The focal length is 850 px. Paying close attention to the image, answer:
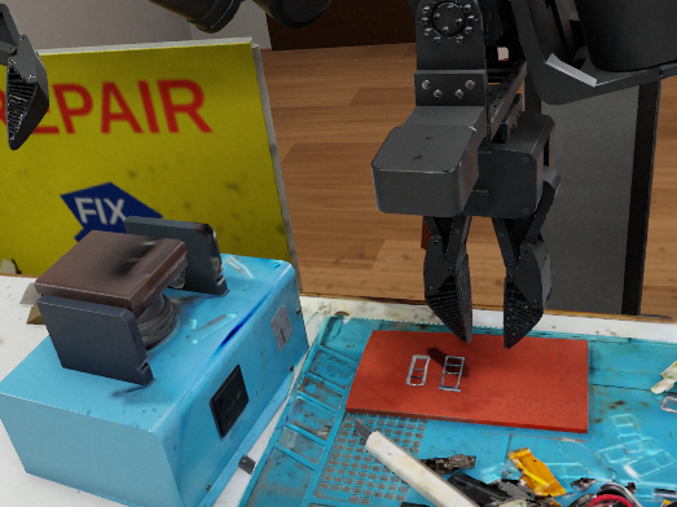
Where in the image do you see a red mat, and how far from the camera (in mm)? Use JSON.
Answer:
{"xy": [532, 393], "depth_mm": 656}

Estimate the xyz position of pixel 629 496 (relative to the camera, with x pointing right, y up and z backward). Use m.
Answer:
(0.186, -0.157, -0.563)

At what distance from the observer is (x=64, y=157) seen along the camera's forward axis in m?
1.254

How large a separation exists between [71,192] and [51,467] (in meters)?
0.734

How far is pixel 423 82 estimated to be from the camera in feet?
1.599

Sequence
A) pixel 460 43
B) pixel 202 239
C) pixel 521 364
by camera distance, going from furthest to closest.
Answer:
pixel 521 364 → pixel 202 239 → pixel 460 43

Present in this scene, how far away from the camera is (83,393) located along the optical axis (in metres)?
0.584

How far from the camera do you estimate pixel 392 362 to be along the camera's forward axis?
70.4 centimetres

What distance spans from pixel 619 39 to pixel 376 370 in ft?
1.085

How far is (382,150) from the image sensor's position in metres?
0.459

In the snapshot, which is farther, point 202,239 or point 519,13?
point 202,239

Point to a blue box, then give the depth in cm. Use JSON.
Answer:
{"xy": [163, 397], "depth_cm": 57.1}

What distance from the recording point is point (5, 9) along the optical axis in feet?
2.297

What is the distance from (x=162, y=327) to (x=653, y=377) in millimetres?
371

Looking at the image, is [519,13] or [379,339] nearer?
[519,13]

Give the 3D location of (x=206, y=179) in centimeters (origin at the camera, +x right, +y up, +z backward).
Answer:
(-18.8, 10.5, -119.5)

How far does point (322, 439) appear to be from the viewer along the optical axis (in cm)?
64.7

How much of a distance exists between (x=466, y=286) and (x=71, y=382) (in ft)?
0.973

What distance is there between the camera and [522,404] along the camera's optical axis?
2.125 feet
